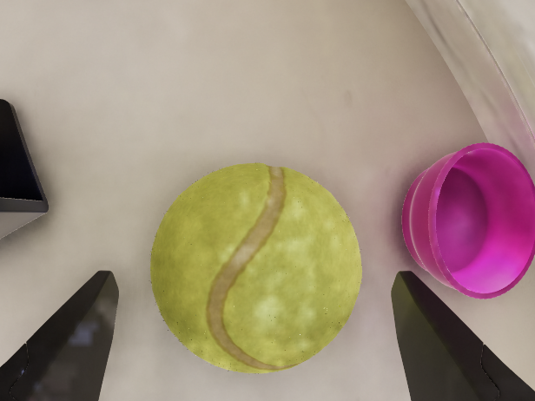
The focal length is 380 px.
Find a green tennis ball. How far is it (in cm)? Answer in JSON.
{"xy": [229, 301], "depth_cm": 8.4}
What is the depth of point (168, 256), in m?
0.093
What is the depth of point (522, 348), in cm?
16.8
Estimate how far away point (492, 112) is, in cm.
14.6
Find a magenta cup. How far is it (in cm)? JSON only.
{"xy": [488, 200], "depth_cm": 14.9}
